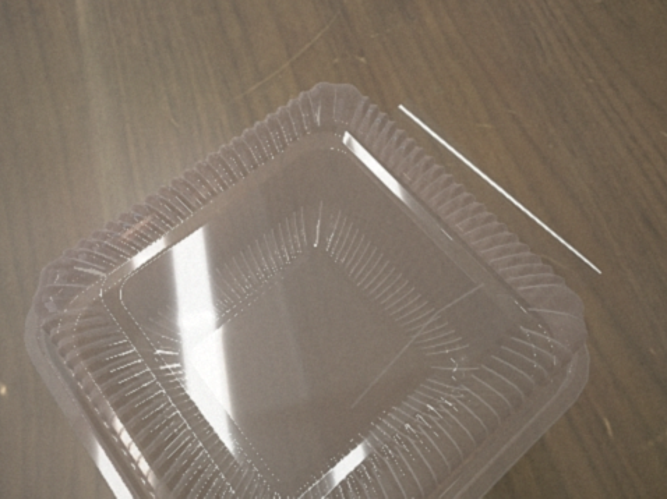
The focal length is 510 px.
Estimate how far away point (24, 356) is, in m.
0.192
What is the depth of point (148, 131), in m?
0.230
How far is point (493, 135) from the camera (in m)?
0.230
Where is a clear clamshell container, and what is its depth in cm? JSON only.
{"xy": [306, 354], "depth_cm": 10.8}
